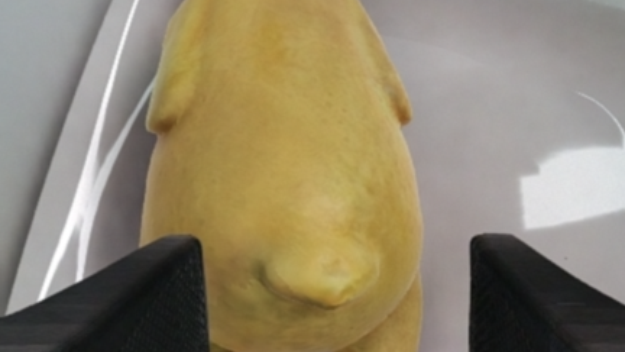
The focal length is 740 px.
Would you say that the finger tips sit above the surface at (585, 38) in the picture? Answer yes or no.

No.

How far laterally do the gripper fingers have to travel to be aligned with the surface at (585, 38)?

Something like 87mm to the right.

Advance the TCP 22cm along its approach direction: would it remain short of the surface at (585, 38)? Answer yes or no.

No

